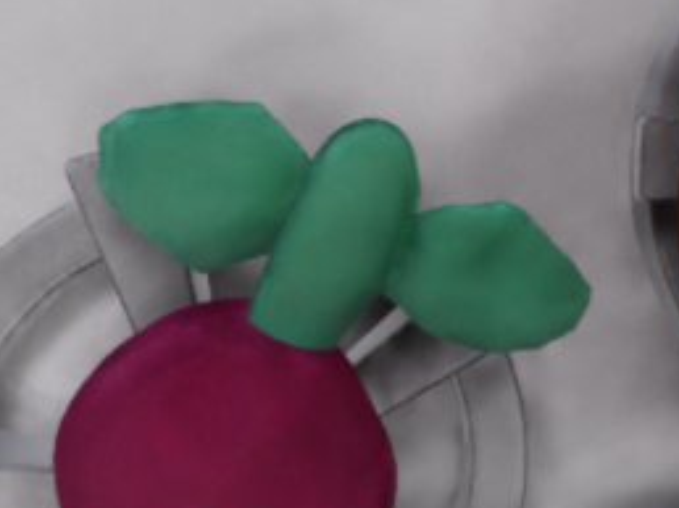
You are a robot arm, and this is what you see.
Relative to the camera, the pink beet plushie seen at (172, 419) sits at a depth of 0.154 meters.
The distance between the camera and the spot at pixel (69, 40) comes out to 0.211 meters.
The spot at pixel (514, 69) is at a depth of 0.211 meters.
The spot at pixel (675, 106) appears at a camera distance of 0.199 meters.
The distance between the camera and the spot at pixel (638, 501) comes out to 0.221 meters.
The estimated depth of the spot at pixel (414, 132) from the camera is 0.212 meters.
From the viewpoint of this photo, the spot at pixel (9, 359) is 0.215 meters away.
